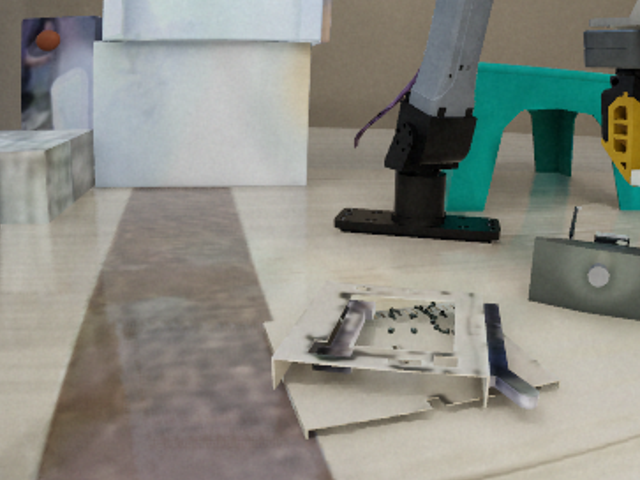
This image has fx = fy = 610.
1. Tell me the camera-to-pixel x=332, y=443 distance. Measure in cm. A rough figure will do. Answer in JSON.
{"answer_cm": 32}
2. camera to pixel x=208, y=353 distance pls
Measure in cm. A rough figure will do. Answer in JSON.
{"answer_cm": 42}
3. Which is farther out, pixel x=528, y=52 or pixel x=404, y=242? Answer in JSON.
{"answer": "pixel x=528, y=52"}
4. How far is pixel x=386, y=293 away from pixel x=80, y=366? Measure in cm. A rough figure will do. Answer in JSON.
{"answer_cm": 23}
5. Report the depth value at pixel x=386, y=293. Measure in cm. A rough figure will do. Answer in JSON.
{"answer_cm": 46}
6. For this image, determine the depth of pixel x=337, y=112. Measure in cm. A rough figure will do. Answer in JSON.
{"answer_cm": 187}
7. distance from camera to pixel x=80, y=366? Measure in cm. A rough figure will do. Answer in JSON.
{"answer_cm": 39}
